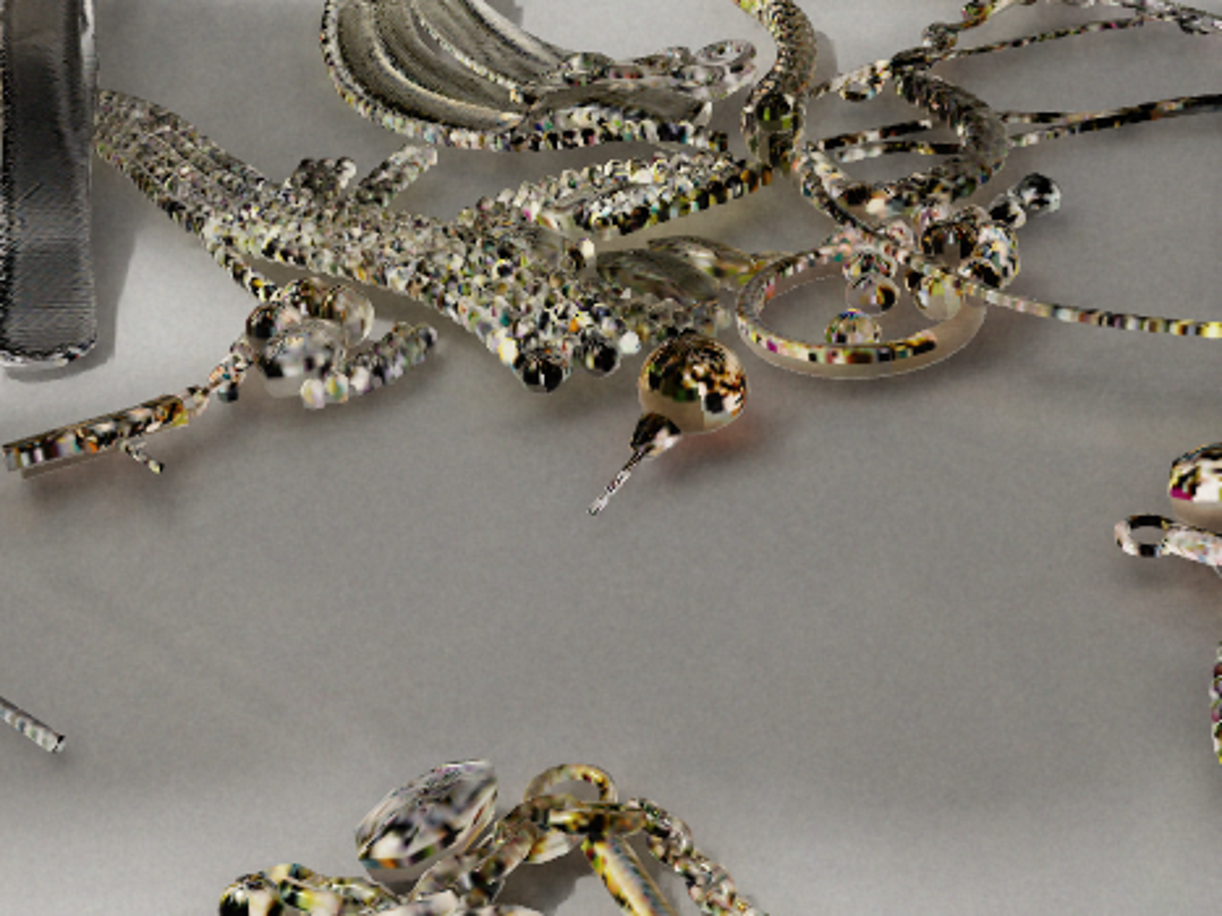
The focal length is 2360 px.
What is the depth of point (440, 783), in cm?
14.6
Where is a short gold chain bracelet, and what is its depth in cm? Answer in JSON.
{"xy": [425, 830], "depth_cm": 14.3}
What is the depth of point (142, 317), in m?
0.226
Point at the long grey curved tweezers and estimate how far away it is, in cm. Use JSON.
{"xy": [66, 74], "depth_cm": 26.4}
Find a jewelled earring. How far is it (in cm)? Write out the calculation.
Pixel: (338, 317)
Edge pixels: (3, 460), (370, 321)
Size in pixels = sqrt((370 - 3)^2 + (460 - 321)^2) = 392 px
Real size ≈ 3.5 cm
Distance from the camera = focal length * real size / size in pixels = 2360 * 3.5 / 392 = 21.1 cm
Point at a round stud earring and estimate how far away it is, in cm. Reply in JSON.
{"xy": [679, 378], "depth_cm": 18.3}
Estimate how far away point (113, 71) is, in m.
0.291
